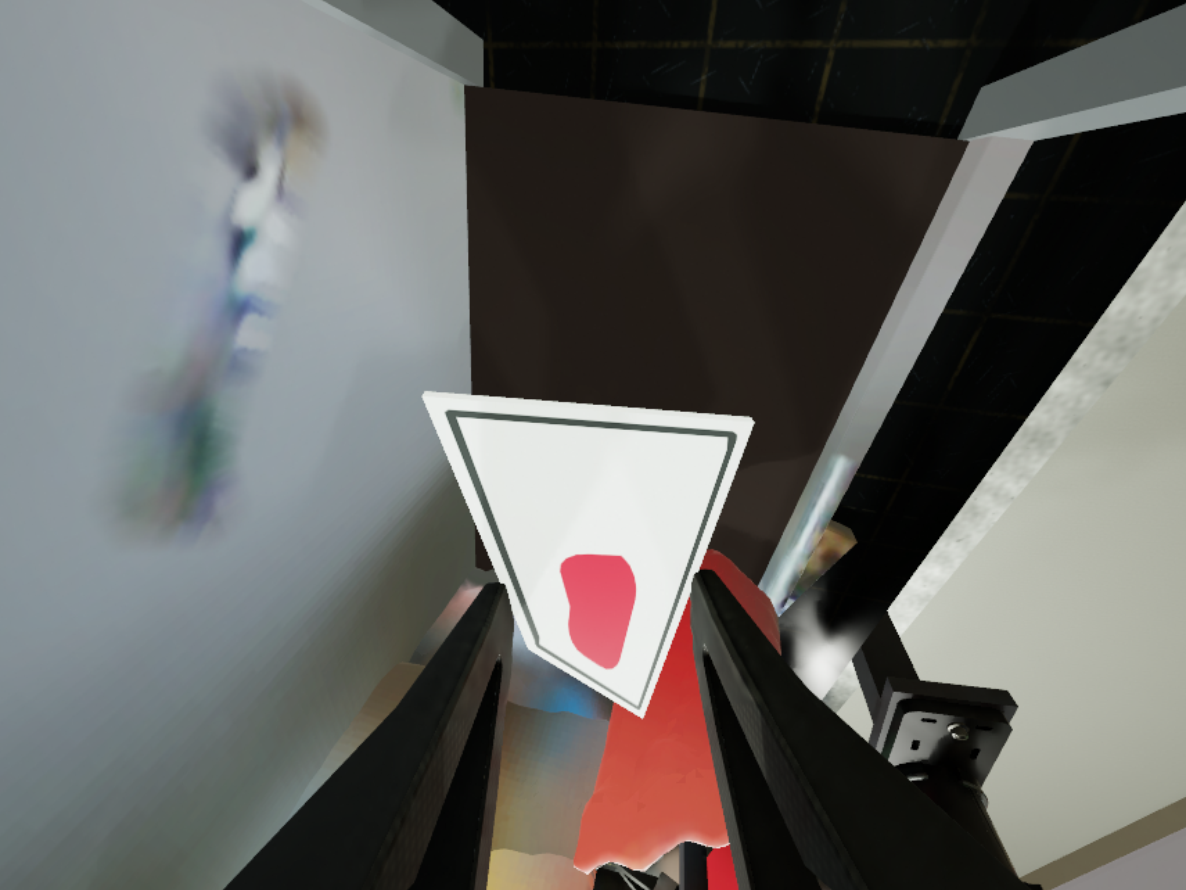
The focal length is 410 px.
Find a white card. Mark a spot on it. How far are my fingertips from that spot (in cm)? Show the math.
Where the fingertips would meet: at (600, 593), depth ≈ 9.8 cm
White card: at (585, 528), depth ≈ 8.3 cm
Ahead = object depth − fingertip depth = 8.3 − 9.8 = -1.5 cm
Right of the fingertips ≈ -0.3 cm
Down from the fingertips ≈ -1.8 cm
Total distance = √(ahead² + right² + down²) = √((-1.5)² + (-0.3)² + (-1.8)²) = 2.4 cm
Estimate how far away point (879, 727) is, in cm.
35.1
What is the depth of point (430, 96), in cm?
17.6
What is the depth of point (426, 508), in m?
0.250
